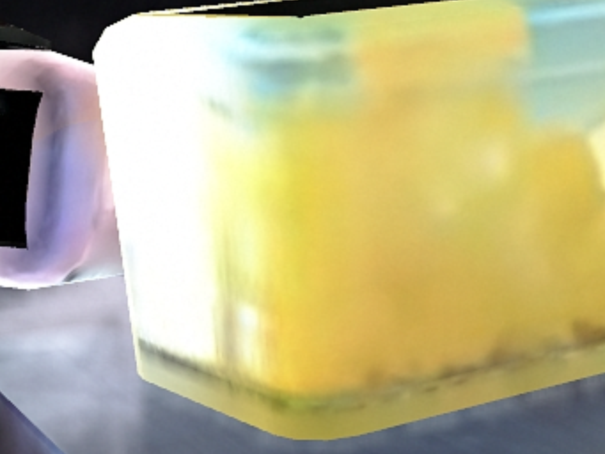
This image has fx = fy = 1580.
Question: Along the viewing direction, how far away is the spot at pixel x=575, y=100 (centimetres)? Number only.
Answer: 56.0

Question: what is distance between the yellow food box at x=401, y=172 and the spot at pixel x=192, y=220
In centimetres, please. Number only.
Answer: 8.1

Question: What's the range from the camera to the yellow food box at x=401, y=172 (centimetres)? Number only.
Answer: 52.5

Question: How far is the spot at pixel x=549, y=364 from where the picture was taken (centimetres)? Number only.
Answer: 57.6

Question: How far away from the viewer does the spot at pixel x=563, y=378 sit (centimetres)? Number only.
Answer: 58.1

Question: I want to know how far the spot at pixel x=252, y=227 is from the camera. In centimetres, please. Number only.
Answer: 52.5

